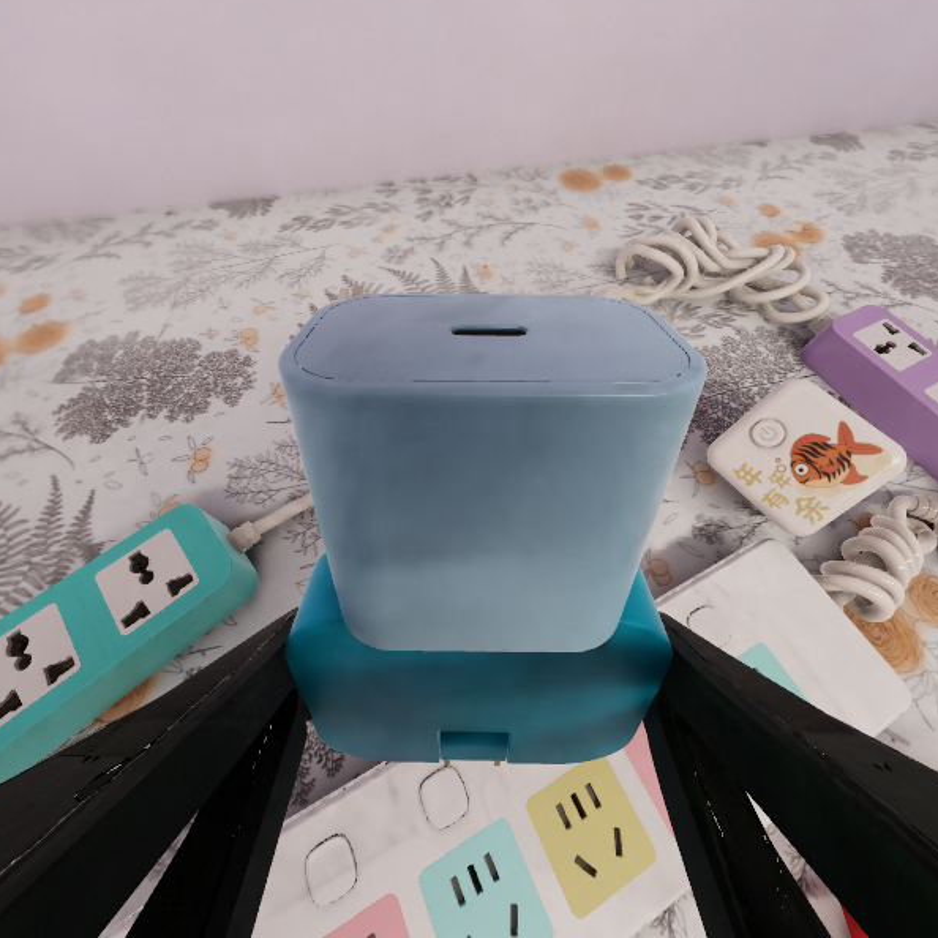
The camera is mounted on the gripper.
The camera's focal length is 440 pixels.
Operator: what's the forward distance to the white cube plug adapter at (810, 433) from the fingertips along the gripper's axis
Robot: 115 millimeters
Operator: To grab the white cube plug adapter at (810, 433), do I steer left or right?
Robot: right
